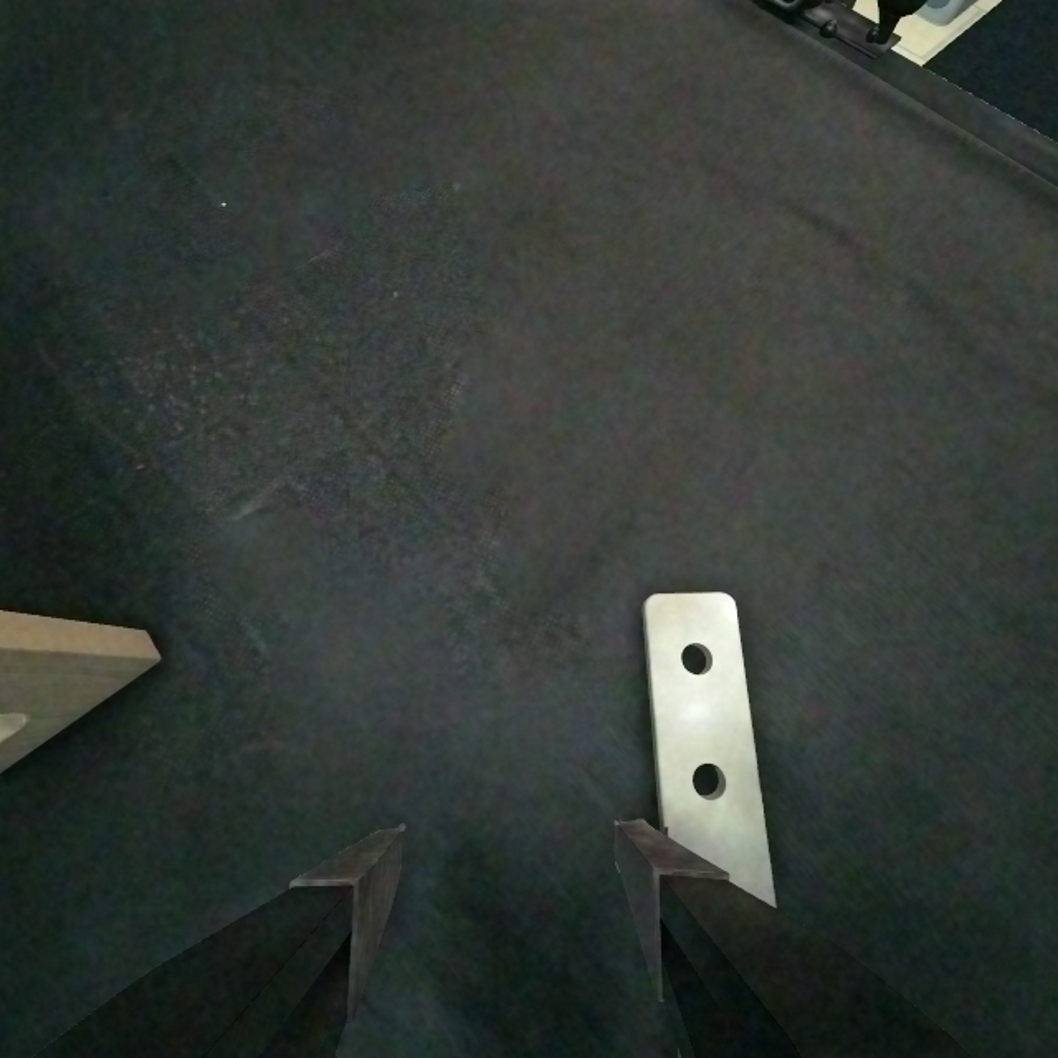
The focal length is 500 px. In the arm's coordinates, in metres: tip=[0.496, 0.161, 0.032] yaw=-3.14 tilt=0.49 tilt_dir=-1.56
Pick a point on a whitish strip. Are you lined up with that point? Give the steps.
Whitish strip: at (713, 731)
Going straight down, the gripper lands at: (513, 809)
Offset right in the picture ≈ 0.062 m
Offset up in the picture ≈ 0.023 m
Picture right, in the arm's axes = (cos(yaw), sin(yaw)) = (cos(-3.14), sin(-3.14)) = (-1.000, -0.002)
Picture up, in the arm's axes = (-sin(yaw), cos(yaw)) = (0.002, -1.000)
Move = offset right × picture right + offset up × picture up = 0.062 × (-1.000, -0.002) + 0.023 × (0.002, -1.000) = (-0.062, -0.023) m
Target = tip + move = (0.496, 0.161) + (-0.062, -0.023) = (0.434, 0.138) m
Length of the move = √((-0.062)² + (-0.023)²) = 0.066 m
Lined up (within 0.02 m)? 0.066 ≥ 0.02, so no
